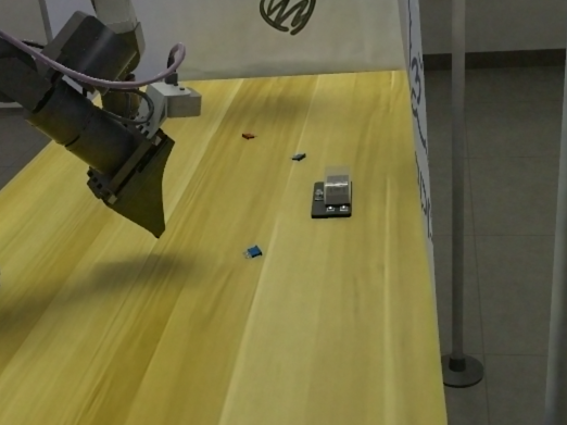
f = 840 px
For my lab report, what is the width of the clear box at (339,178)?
0.033 m
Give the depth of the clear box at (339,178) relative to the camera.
1.060 m
